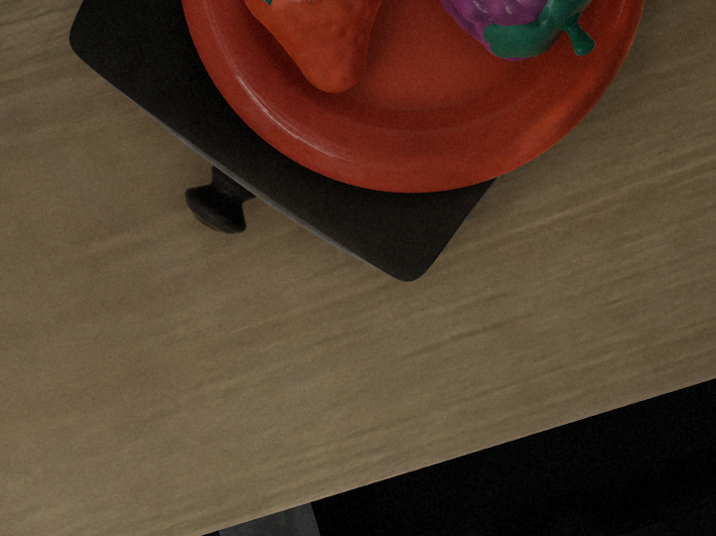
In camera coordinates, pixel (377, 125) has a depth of 42.8 centimetres.
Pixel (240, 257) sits 51.0 centimetres from the camera.
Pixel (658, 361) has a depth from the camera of 50.9 centimetres.
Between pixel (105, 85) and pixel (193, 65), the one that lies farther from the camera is pixel (105, 85).
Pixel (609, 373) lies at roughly 51.0 centimetres from the camera.
